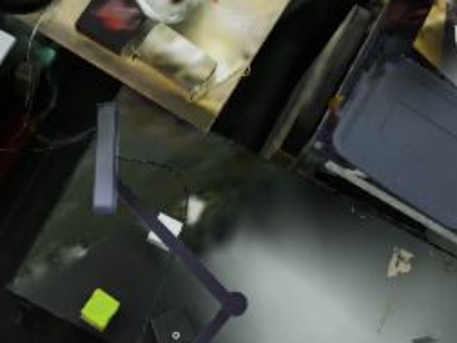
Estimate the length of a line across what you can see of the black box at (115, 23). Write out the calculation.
Actual span ≈ 11.9 cm
Edge pixels: (89, 5), (134, 36)
Span in the image = √((134 - 89)² + (36 - 5)²) = 55 px
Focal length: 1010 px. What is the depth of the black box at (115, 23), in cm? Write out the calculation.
Distance = focal length × actual span / span in the image = 1010 × 11.9 / 55 = 218.5 cm
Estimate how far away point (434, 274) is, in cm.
223.2
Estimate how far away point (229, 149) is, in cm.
223.1
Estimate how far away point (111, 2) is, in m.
2.212
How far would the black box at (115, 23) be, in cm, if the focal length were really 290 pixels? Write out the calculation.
Distance = focal length × actual span / span in the image = 290 × 11.9 / 55 = 62.7 cm
